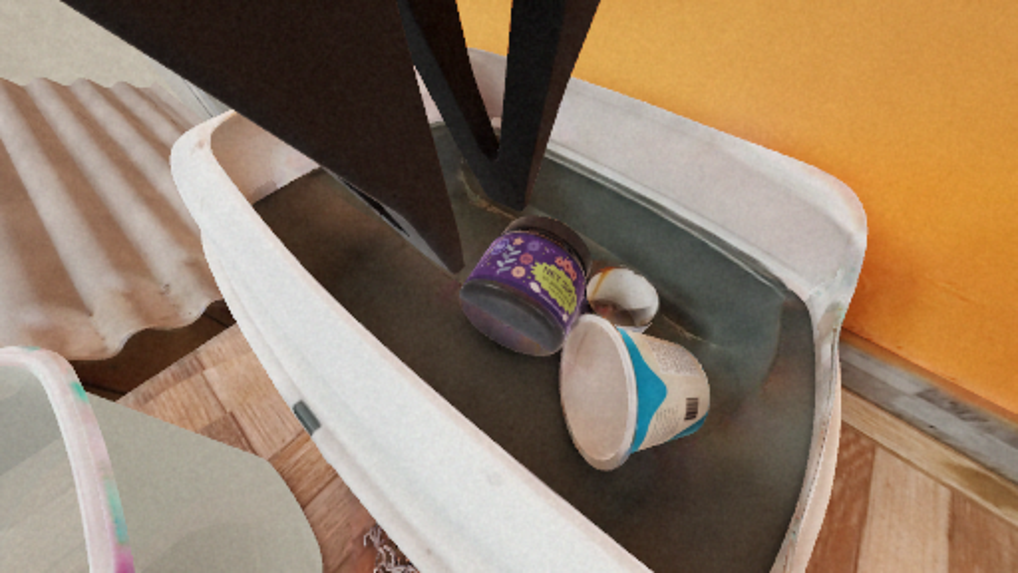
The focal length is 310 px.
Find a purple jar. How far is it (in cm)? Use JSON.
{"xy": [523, 289], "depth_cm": 21.7}
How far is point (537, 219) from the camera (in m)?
0.262
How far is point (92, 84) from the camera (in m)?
0.842
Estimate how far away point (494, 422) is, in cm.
25.6
